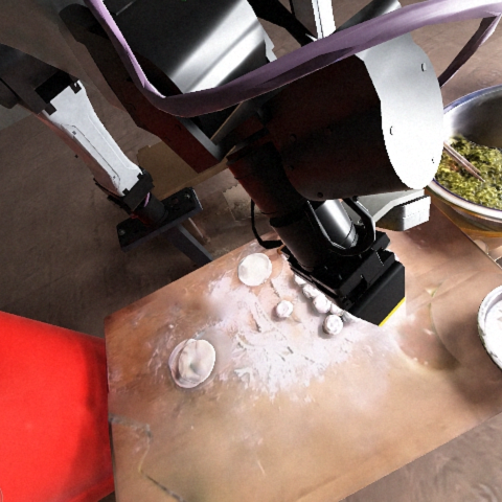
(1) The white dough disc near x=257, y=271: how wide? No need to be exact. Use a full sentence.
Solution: The real width of the white dough disc near x=257, y=271 is roughly 0.07 meters.
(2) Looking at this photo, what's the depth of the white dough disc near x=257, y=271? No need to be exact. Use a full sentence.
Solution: Looking through the camera, the white dough disc near x=257, y=271 is about 0.48 meters away.
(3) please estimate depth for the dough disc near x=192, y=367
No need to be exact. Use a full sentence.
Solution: The camera sees the dough disc near x=192, y=367 at a depth of 0.42 meters.
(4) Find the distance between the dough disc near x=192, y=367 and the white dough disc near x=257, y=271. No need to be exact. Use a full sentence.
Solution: The dough disc near x=192, y=367 and the white dough disc near x=257, y=271 are 0.20 meters apart.
